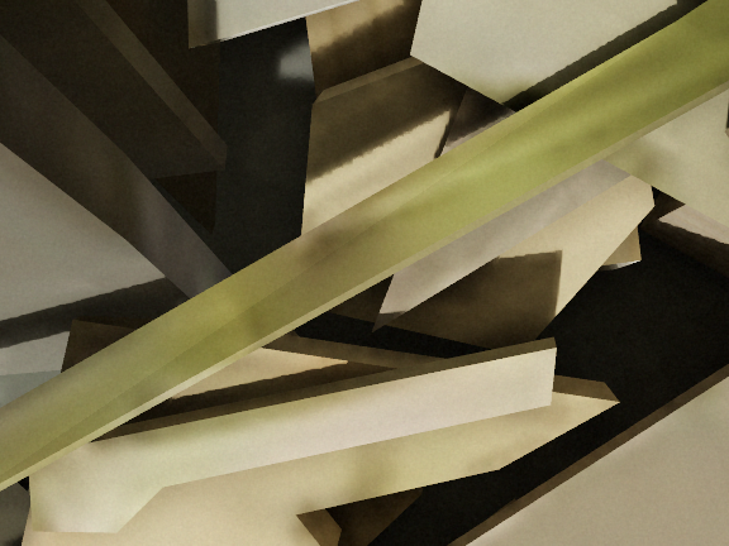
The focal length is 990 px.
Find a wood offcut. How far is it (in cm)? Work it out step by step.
Position in the image: (123, 463)
Edge pixels: (30, 505), (556, 350)
Apparent size = sqrt((556 - 30)^2 + (505 - 350)^2) = 548 px
Real size: about 8.2 cm
Distance from the camera = focal length * real size / apparent size = 990 * 8.2 / 548 = 14.8 cm
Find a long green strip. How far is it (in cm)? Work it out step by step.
Position in the image: (392, 238)
Edge pixels: (317, 226), (356, 294)
Apparent size = sqrt((356 - 317)^2 + (294 - 226)^2) = 78 px
Real size: about 1.1 cm
Distance from the camera = focal length * real size / apparent size = 990 * 1.1 / 78 = 14.0 cm
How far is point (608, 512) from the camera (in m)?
0.144
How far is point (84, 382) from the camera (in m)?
0.138
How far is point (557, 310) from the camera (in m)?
0.154
